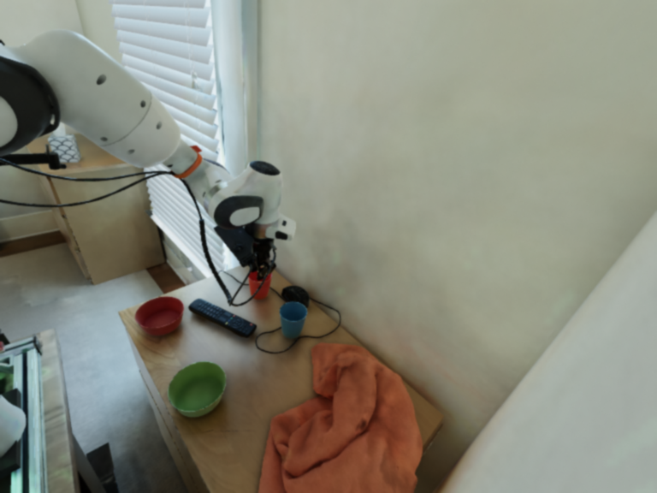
1. Is the camera more than 36 cm away from the red bowl seen at [154, 323]?
Yes
2. Of the black remote control seen at [204, 306] and the green bowl seen at [195, 385], which has the smaller depth? Use a full sentence.
Checking the black remote control seen at [204, 306] against the green bowl seen at [195, 385], the one with less depth is the green bowl.
3. depth from camera for the blue cup seen at [288, 311]
[centimeters] Use a full sentence.
The blue cup seen at [288, 311] has a depth from the camera of 87.9 cm.
4. How much farther off is the spot at pixel [503, 182] than the spot at pixel [72, 115] (centimeters)? Use a full sentence.
Compared with the spot at pixel [72, 115], the spot at pixel [503, 182] is farther from the lens by 14.2 cm.
